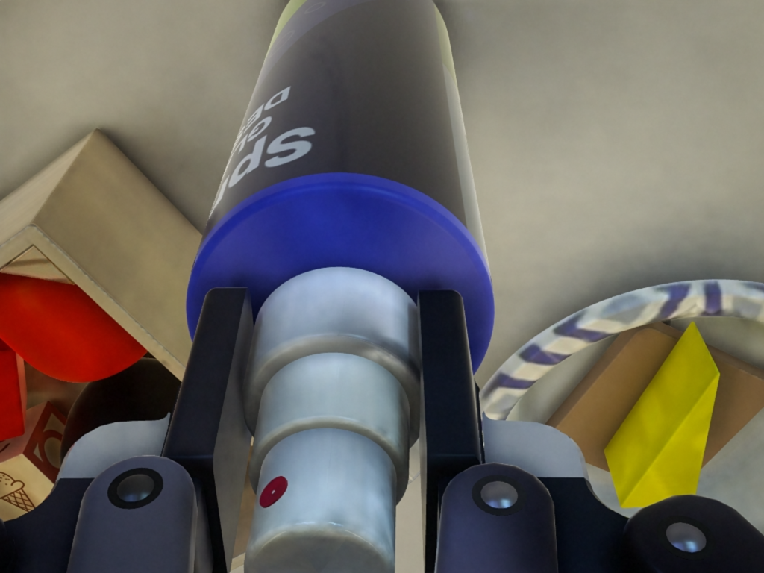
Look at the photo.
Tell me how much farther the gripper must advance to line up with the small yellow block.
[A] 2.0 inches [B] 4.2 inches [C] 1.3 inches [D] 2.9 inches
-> [B]
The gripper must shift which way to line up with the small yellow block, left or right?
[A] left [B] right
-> [B]
